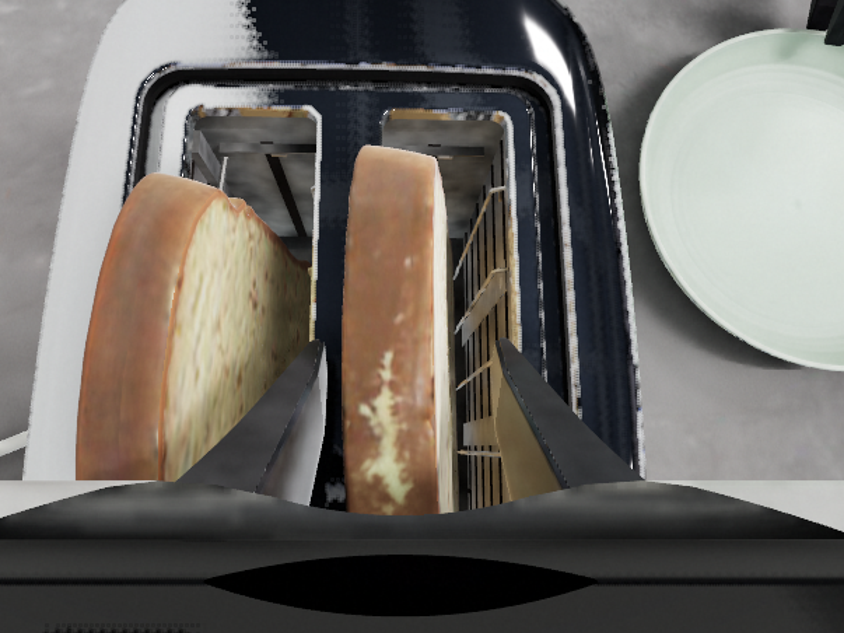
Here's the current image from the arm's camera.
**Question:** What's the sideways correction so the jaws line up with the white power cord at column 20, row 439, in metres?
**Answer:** 0.184 left

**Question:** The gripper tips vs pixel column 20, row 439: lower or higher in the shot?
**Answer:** Higher.

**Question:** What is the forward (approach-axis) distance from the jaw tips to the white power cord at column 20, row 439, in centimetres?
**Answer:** 9.1

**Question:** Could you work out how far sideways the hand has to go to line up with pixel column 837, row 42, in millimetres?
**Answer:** 239 right

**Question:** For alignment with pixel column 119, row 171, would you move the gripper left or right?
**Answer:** left

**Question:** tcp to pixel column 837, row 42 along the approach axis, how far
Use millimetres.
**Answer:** 254

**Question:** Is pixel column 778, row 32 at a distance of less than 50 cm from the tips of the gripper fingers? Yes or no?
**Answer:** Yes.

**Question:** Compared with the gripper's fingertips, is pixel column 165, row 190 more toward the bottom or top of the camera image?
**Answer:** Top.

